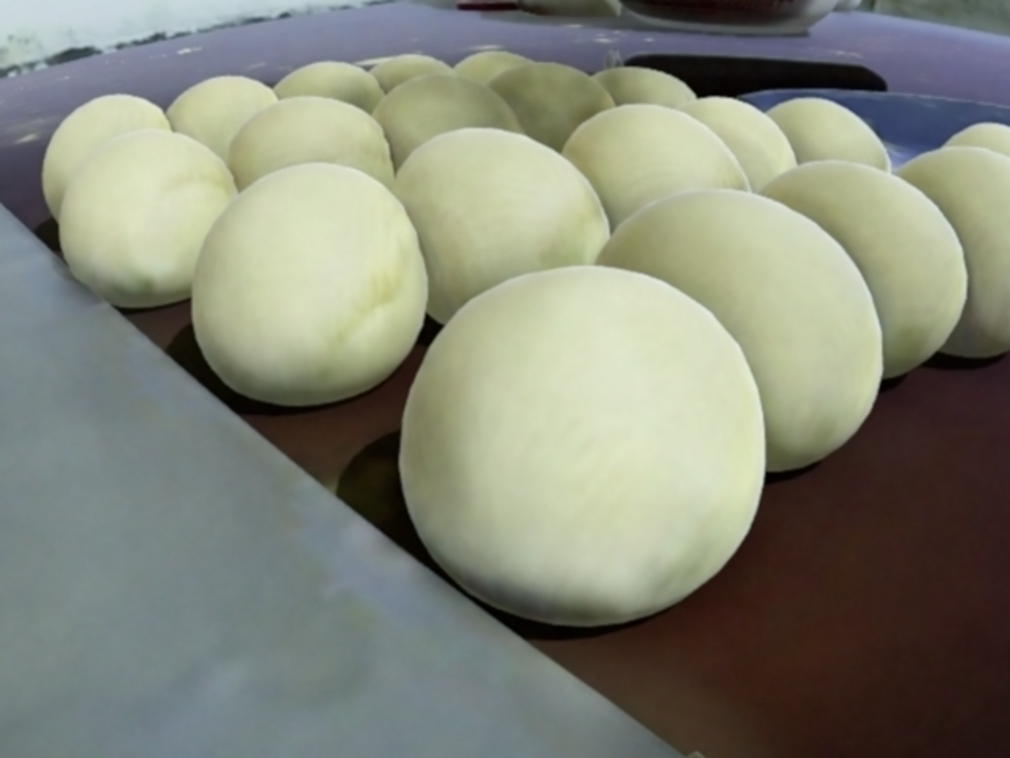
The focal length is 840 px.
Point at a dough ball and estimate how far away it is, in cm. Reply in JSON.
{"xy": [292, 299], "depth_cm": 9.3}
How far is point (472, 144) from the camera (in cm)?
11.1
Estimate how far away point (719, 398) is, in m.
0.066
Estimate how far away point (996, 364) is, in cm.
10.9
